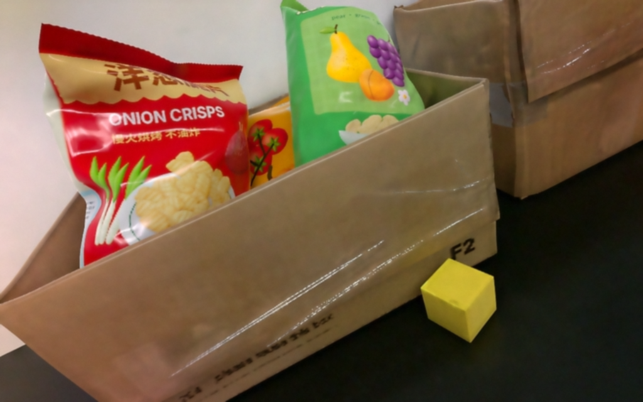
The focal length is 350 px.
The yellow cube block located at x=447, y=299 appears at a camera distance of 9.0 inches.
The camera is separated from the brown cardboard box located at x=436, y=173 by 8.8 inches.
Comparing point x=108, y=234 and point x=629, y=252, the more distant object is point x=629, y=252.
